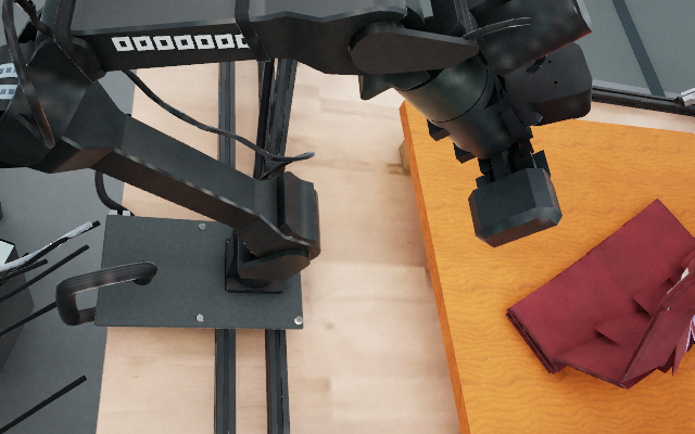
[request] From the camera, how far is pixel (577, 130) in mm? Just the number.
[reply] 892
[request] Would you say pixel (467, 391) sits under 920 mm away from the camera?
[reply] yes
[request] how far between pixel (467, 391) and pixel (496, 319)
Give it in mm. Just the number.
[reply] 95
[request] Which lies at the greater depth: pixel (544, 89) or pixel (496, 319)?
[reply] pixel (496, 319)
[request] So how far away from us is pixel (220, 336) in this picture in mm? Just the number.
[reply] 652
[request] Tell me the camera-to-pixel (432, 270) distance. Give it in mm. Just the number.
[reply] 715
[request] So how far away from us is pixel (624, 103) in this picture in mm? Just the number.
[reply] 1078
